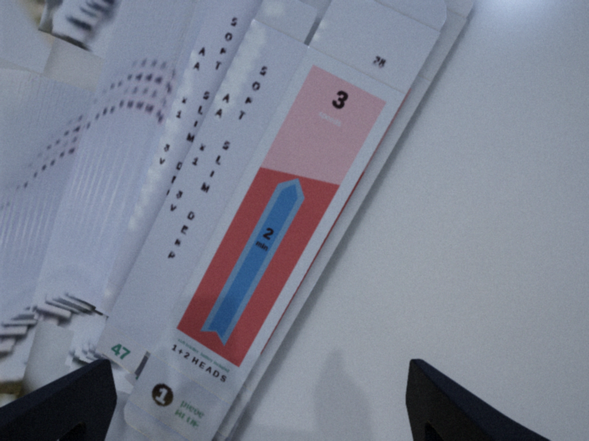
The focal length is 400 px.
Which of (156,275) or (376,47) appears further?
(156,275)

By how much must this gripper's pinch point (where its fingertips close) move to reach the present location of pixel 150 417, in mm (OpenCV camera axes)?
(-63, 57, 96)

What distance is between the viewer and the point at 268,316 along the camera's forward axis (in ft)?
0.606

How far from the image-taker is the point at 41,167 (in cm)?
29.1

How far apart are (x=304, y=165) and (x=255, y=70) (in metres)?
0.048

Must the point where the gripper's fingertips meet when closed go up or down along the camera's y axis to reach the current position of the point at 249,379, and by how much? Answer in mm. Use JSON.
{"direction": "down", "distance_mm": 35}

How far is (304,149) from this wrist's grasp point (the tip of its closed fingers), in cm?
10.3

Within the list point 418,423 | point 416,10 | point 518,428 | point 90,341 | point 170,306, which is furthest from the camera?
point 90,341

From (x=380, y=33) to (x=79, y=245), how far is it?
7.34 inches

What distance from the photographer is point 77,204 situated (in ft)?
0.720

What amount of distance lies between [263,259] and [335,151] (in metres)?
0.059

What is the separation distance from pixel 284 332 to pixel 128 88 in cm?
14.9

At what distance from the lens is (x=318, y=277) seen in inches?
7.19

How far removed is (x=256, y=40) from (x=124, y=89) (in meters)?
0.081

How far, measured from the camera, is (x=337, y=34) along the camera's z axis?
17.0 centimetres

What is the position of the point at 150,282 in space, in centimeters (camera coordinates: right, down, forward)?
(-7.0, 3.0, 19.5)

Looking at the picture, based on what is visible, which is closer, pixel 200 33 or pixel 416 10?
pixel 416 10

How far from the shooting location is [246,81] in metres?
0.179

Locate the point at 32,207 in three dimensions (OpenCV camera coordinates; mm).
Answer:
(-192, -9, 293)

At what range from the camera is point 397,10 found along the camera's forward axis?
0.165 m

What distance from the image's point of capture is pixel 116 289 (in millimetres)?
208

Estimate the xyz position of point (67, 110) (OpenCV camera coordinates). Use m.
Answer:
(-0.166, -0.080, 0.291)

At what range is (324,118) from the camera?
0.569 ft

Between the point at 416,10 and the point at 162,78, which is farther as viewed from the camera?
the point at 162,78

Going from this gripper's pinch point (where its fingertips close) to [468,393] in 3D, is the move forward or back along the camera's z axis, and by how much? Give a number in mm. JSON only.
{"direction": "back", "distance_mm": 25}

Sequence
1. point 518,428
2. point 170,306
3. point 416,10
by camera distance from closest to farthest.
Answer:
point 518,428 → point 416,10 → point 170,306

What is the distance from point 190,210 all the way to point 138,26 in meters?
0.105
